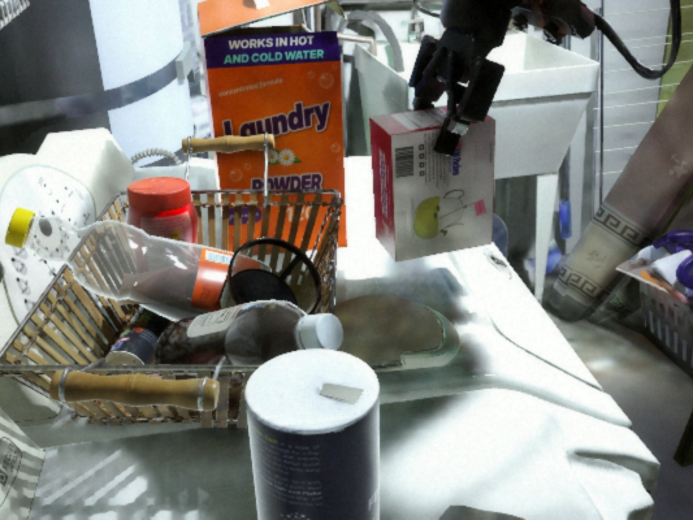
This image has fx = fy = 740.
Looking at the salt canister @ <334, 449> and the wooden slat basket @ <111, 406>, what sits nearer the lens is the salt canister.
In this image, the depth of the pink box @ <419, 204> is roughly 78.3cm.
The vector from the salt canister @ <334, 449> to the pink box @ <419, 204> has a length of 39.3cm.
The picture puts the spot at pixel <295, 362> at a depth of 49.3cm.
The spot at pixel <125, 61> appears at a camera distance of 131.9cm.
